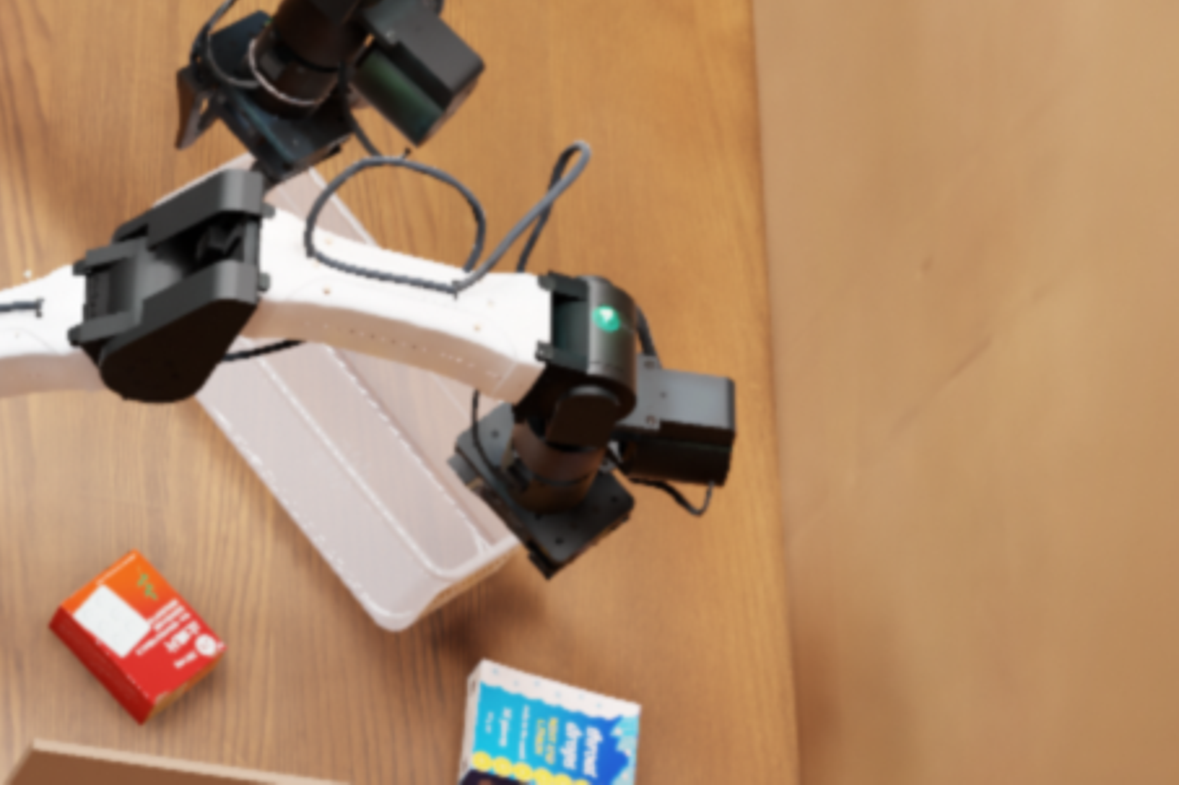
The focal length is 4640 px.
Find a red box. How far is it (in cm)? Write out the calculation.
Position in the image: (144, 622)
Opposite edges: (88, 583), (186, 689)
Apparent span = √((186 - 88)² + (689 - 583)²) = 144 px
Physical span ≈ 9.1 cm
Depth = focal length · physical span / apparent span = 4640 · 9.1 / 144 = 293.2 cm
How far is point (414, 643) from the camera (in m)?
3.009
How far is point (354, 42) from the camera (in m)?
2.868
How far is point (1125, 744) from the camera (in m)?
2.682
